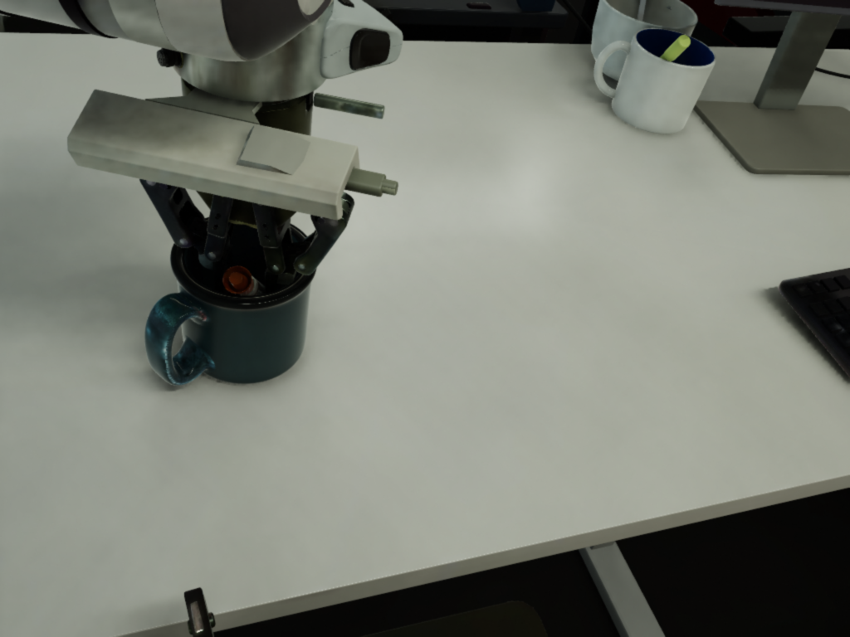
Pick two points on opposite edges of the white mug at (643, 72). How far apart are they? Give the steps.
Actual span ≈ 13.5 cm
Opposite edges: (601, 51), (698, 99)
Apparent span = √((698 − 601)² + (99 − 51)²) = 108 px
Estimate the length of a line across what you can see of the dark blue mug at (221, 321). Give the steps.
Actual span ≈ 11.9 cm
Opposite edges: (151, 309), (306, 337)
Apparent span = √((306 − 151)² + (337 − 309)²) = 158 px
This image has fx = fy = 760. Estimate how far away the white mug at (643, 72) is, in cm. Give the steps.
Depth = focal length × actual span / apparent span = 760 × 13.5 / 108 = 95.0 cm
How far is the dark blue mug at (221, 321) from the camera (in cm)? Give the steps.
Depth = focal length × actual span / apparent span = 760 × 11.9 / 158 = 57.2 cm
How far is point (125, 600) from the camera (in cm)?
45.4
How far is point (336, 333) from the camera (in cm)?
63.8
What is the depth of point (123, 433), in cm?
53.6
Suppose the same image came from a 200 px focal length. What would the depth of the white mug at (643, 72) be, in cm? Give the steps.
Depth = focal length × actual span / apparent span = 200 × 13.5 / 108 = 25.0 cm
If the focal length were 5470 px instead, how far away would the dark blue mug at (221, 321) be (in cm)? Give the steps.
Depth = focal length × actual span / apparent span = 5470 × 11.9 / 158 = 412.0 cm
